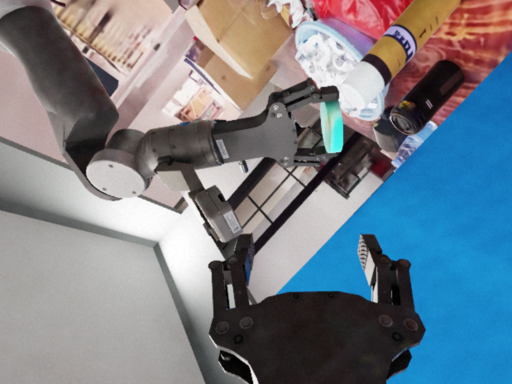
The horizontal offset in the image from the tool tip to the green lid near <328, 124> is 1.3 inches right.
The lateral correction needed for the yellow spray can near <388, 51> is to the right.
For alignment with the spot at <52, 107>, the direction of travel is left.
